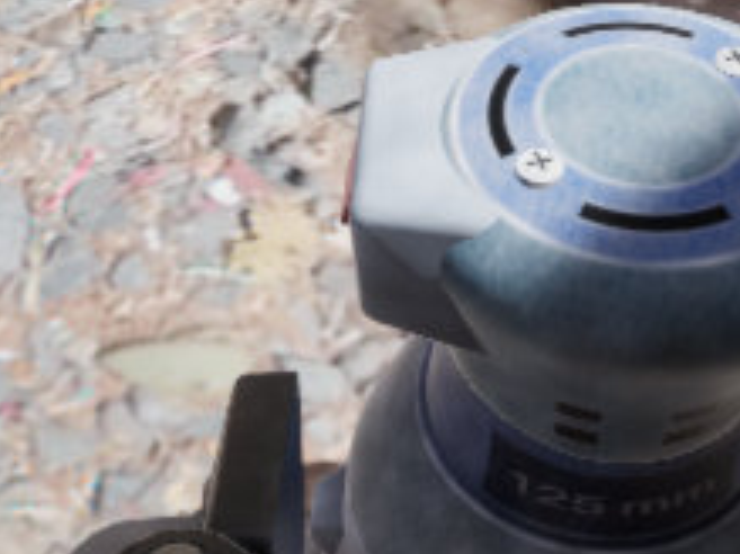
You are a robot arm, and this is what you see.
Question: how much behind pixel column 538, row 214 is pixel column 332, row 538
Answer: approx. 0.093 m

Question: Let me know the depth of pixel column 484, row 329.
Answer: approx. 0.196 m

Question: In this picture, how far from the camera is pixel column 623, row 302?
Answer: approx. 0.180 m

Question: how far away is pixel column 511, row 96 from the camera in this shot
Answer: approx. 0.200 m

